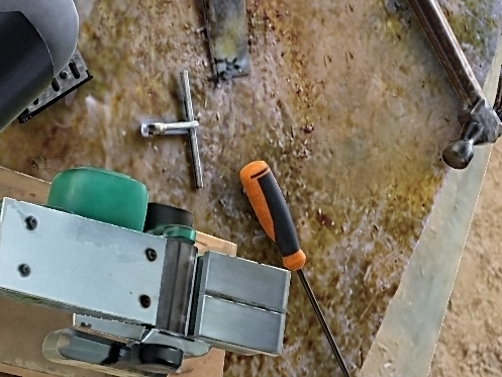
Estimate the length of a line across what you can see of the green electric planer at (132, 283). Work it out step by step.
Real size ≈ 16.0 cm
Edges: (84, 367), (176, 207)
Apparent size = √((176 − 84)² + (367 − 207)²) = 185 px
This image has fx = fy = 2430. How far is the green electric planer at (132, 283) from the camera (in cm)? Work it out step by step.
Depth = focal length × real size ÷ apparent size = 2430 × 16.0 ÷ 185 = 210.2 cm
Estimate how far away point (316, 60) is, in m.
2.359
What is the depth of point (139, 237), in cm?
200.5
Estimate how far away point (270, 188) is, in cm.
225.8
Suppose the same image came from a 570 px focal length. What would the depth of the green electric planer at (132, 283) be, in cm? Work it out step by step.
Depth = focal length × real size ÷ apparent size = 570 × 16.0 ÷ 185 = 49.3 cm
